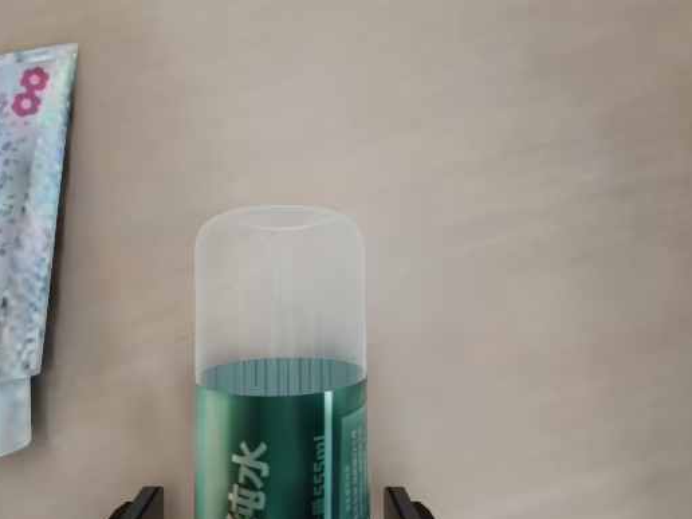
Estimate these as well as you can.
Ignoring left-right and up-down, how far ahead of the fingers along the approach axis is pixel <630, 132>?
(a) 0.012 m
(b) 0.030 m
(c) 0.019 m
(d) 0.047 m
b
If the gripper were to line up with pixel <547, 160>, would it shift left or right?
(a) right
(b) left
a
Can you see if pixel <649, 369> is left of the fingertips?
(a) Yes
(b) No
b
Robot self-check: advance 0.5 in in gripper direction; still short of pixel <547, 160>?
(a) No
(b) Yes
b
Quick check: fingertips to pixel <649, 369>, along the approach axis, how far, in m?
0.025 m.
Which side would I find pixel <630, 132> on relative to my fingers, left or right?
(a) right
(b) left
a
